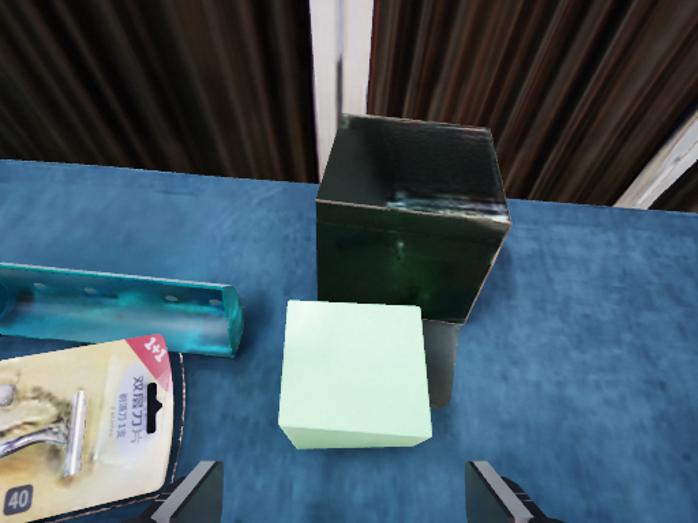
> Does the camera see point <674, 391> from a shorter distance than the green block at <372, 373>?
no
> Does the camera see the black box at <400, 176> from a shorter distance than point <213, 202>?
yes
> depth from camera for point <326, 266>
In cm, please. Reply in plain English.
The z-distance from the camera to point <326, 266> is 24.5 centimetres.
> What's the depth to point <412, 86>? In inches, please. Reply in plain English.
The z-distance from the camera to point <412, 86> is 15.6 inches.
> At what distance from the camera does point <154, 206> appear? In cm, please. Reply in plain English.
The z-distance from the camera to point <154, 206> is 32.7 centimetres.
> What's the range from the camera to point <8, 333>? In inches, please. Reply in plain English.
The estimated depth of point <8, 333> from the camera is 10.0 inches.
